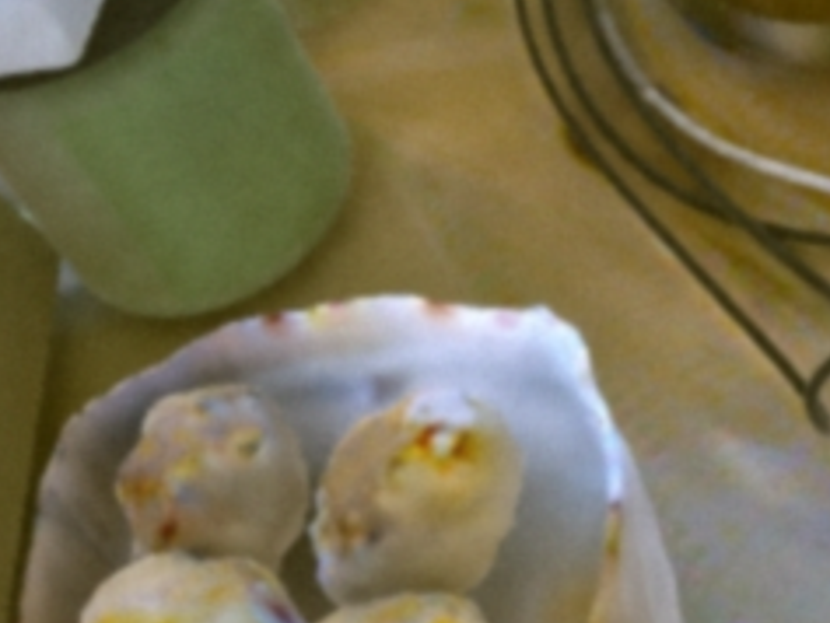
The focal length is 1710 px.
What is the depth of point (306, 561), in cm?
32.8
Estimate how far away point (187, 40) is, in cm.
44.4
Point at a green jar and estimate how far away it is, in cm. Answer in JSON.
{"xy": [204, 113], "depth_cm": 45.8}
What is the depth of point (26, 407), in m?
0.483
